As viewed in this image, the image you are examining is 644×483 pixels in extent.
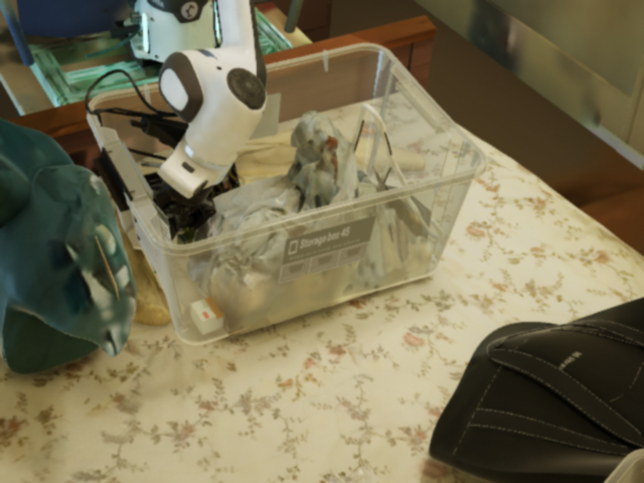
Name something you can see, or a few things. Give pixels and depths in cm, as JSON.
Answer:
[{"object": "white hanger", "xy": [361, 115], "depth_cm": 169.2}]

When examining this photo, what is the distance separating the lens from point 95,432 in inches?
62.29

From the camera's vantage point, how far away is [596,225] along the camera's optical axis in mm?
2060

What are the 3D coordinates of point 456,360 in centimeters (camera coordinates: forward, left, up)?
(173.3, -21.0, -18.6)

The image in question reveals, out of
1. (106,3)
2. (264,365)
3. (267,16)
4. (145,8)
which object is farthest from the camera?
(267,16)

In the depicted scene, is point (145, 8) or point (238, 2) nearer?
point (238, 2)

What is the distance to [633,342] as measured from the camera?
5.201ft

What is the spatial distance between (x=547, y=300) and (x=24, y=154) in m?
0.880

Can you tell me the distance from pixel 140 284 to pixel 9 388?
0.259 m

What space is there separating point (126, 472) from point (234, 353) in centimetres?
27.3

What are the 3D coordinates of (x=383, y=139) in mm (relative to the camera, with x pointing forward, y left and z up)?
(1688, -94, 155)

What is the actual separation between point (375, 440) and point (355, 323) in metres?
0.244

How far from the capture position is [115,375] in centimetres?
166.2

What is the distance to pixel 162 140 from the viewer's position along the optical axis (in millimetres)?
1758

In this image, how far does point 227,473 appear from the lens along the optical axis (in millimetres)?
1538

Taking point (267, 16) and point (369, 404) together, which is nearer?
point (369, 404)

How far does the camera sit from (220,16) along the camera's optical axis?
175.5 cm

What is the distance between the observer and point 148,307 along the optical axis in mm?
1726
